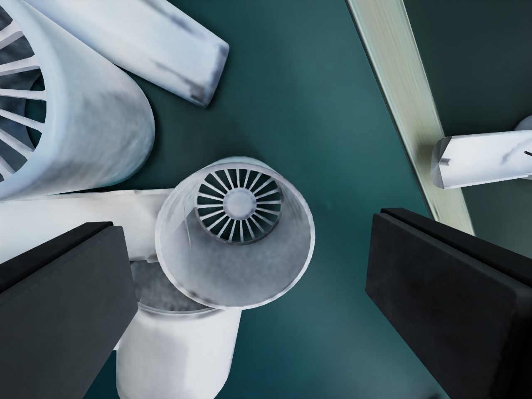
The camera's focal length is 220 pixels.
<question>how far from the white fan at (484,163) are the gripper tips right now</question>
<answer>19.3 centimeters</answer>
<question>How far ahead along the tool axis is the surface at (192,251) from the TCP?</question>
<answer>3.9 centimeters</answer>
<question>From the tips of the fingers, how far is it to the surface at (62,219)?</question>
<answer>9.8 centimeters</answer>
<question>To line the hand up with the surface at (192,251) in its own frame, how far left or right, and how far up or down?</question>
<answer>left by 2.8 centimeters, down by 1.6 centimeters</answer>
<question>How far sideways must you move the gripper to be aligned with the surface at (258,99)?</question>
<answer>right by 0.6 centimeters</answer>
